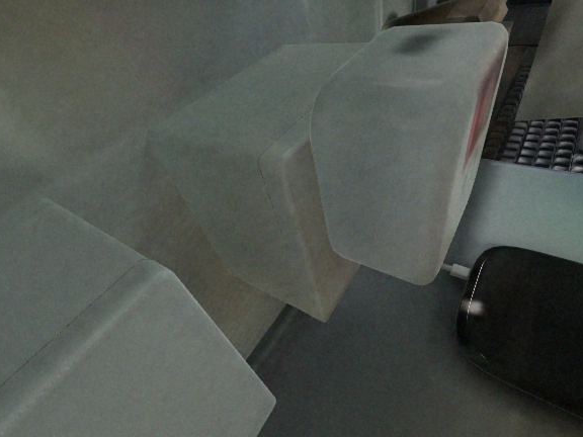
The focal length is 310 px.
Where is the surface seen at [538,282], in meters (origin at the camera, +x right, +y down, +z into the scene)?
(0.170, 0.044, 0.207)

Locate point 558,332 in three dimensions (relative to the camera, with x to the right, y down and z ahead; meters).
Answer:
(0.163, 0.069, 0.184)

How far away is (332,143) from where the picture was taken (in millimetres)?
77

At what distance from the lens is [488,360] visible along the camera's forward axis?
0.183m

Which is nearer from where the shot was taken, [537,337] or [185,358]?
[185,358]

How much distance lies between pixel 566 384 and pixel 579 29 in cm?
17.7

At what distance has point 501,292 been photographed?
20.8 centimetres

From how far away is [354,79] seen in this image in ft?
0.242

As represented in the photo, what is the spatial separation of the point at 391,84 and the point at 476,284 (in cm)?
19.9

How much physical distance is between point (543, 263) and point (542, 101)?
126 mm

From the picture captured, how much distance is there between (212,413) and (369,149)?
8.1cm

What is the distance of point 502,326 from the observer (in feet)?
0.634

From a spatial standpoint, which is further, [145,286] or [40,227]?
[40,227]

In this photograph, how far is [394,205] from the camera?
78mm

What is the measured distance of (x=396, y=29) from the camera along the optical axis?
0.092 meters

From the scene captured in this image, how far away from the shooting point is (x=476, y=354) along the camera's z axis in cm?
18.7

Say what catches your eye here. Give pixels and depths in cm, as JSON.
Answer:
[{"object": "black electronic gadget", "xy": [554, 320], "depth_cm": 18.9}]

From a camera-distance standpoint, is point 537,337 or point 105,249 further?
point 537,337
